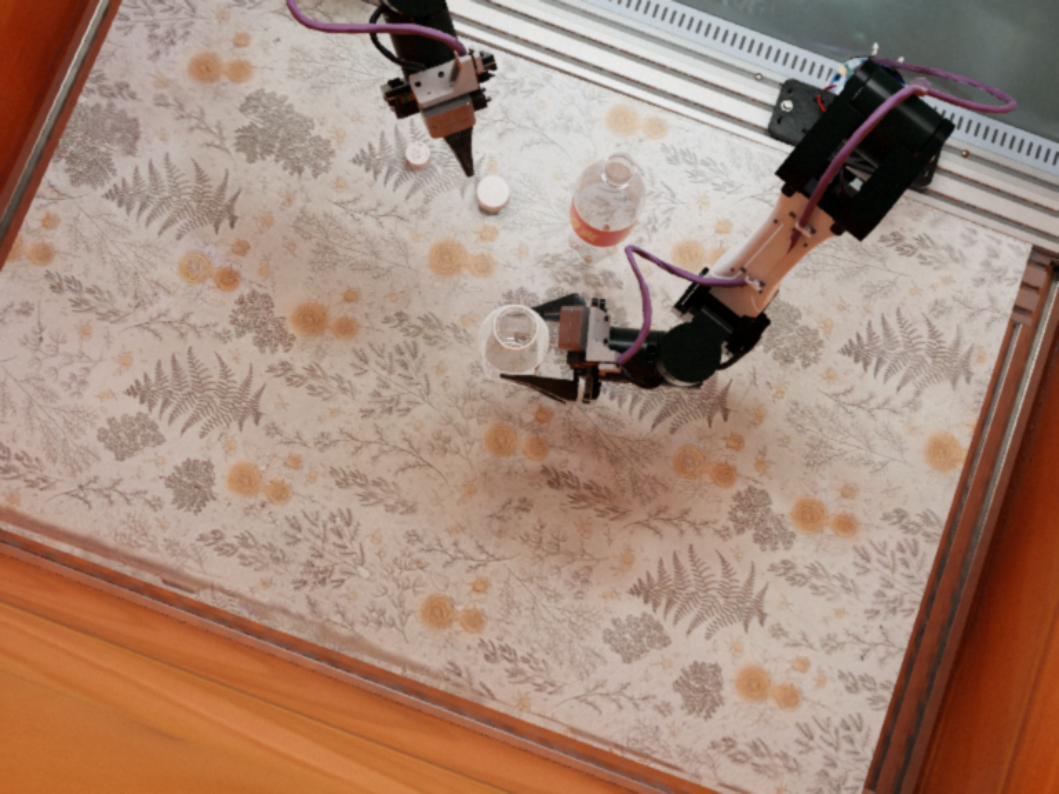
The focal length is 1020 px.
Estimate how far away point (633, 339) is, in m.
1.011
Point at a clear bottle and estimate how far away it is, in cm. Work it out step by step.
Location: (513, 349)
Edge pixels: (478, 344), (548, 344)
Apparent size = 548 - 478 = 70 px
True size ~ 6.8 cm
Depth = focal length * true size / apparent size = 1020 * 6.8 / 70 = 99.1 cm
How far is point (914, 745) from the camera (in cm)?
115.6
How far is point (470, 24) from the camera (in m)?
1.206
